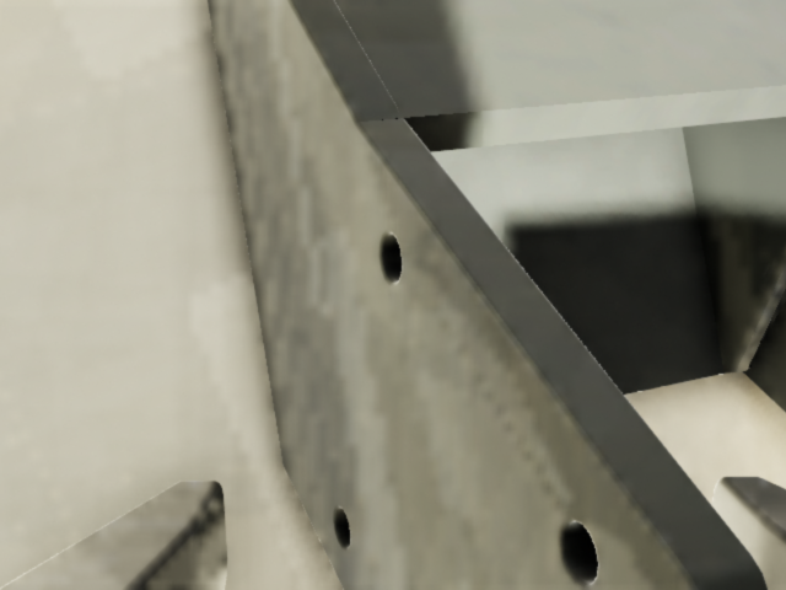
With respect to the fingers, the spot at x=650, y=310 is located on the right.
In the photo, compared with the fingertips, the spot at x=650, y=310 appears higher.
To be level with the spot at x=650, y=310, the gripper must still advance 6.9 centimeters.
